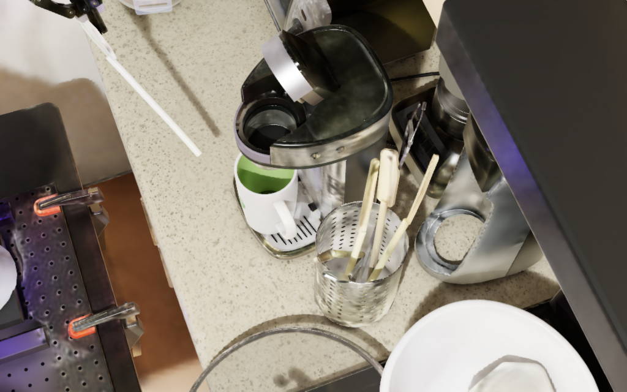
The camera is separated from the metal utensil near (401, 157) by 1.23 m.
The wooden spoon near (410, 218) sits 1.27 m from the camera.
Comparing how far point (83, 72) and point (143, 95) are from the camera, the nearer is point (143, 95).
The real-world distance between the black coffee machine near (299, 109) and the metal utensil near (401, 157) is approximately 0.14 m.
